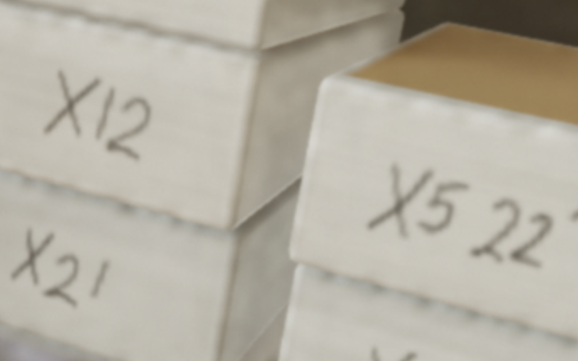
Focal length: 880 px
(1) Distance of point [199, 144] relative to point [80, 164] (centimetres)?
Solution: 3.5 centimetres
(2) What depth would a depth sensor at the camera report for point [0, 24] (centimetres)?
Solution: 23.4 centimetres
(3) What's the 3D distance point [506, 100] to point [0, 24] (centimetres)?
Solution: 13.3 centimetres
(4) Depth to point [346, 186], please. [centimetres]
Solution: 20.3 centimetres
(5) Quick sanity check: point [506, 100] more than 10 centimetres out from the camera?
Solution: yes
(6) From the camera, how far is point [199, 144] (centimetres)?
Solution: 22.2 centimetres
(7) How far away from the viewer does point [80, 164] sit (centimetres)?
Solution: 23.4 centimetres
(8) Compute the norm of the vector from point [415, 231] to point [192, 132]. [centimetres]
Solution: 6.2 centimetres
